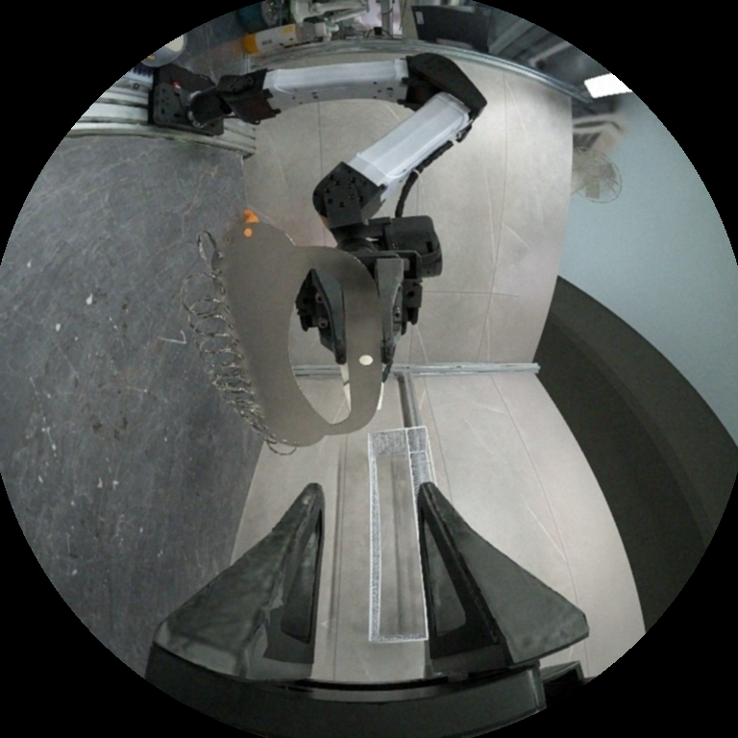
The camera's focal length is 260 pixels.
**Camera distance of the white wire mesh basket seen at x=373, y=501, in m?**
0.471 meters from the camera.

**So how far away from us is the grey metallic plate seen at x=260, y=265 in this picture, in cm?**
Roughly 10.9 centimeters from the viewpoint.

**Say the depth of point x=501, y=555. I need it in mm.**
About 47 millimeters from the camera.

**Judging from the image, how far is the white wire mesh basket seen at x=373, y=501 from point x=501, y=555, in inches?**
Approximately 18.7 inches.

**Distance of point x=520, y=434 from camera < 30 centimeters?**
no

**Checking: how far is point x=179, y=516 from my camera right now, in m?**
About 0.283 meters from the camera.

